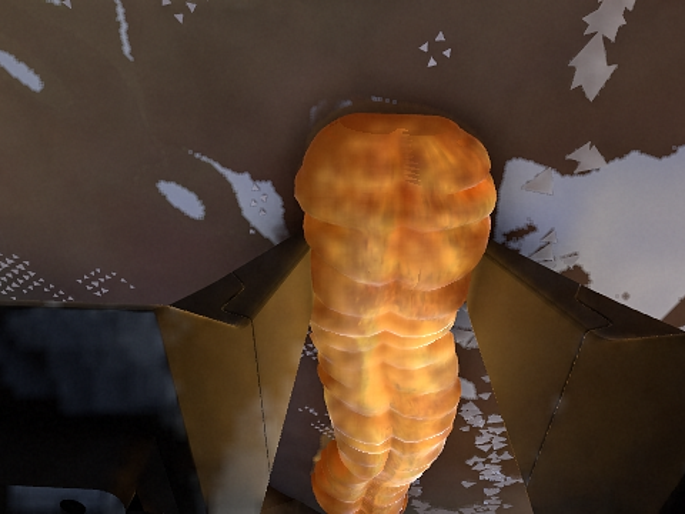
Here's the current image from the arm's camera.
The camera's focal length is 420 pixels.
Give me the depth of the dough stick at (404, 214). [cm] 8.0 centimeters
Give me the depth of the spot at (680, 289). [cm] 11.0 centimeters
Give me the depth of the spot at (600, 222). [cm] 9.7 centimeters
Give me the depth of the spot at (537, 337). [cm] 7.2 centimeters
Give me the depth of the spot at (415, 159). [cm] 7.6 centimeters
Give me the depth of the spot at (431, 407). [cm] 13.2 centimeters
